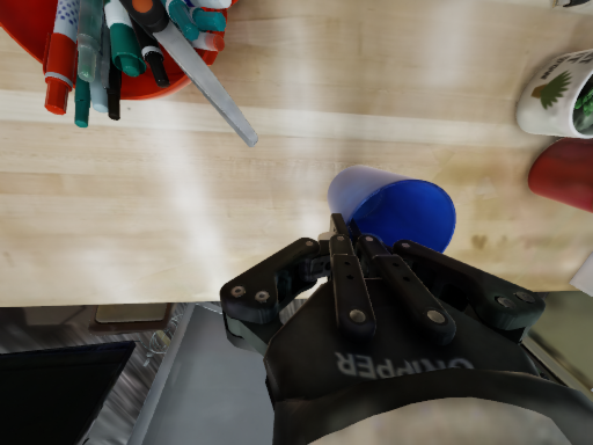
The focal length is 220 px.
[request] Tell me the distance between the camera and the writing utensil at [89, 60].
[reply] 13.3 cm
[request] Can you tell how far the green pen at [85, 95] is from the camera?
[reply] 13.6 cm
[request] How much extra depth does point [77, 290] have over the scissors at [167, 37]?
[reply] 18.2 cm
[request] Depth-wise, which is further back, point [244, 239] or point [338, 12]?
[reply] point [244, 239]
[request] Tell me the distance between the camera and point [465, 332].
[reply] 7.3 cm
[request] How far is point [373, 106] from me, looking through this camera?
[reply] 24.2 cm
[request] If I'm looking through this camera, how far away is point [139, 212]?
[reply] 27.2 cm
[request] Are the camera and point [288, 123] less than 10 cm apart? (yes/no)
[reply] no
